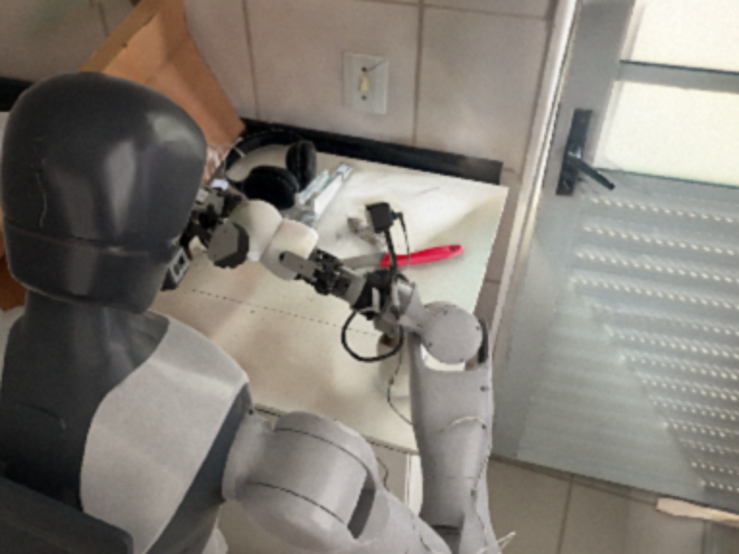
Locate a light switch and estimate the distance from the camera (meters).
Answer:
[365,68], 1.592 meters

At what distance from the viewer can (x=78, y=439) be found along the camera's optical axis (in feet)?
2.584

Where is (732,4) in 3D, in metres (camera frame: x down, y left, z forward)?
(-0.405, -0.535, 1.320)

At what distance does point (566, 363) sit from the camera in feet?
6.637

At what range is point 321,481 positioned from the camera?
840 millimetres

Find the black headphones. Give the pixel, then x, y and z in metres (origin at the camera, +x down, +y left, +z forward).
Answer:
(288, 180), at (-0.182, 0.154, 1.580)

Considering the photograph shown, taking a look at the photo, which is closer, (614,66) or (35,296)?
(35,296)

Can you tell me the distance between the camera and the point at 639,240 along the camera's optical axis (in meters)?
1.699

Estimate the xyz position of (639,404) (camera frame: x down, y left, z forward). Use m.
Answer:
(0.300, -0.630, 2.054)

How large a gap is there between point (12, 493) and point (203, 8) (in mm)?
1109

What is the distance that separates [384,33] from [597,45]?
369mm

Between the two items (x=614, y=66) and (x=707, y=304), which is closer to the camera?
(x=614, y=66)

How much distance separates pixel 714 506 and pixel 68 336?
1.967m

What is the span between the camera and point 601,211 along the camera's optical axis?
5.459 feet

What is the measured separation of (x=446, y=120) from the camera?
1633mm

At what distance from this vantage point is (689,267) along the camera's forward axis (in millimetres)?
1717

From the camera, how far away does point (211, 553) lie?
3.572ft

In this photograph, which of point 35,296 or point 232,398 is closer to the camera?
point 35,296

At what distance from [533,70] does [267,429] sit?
0.886m
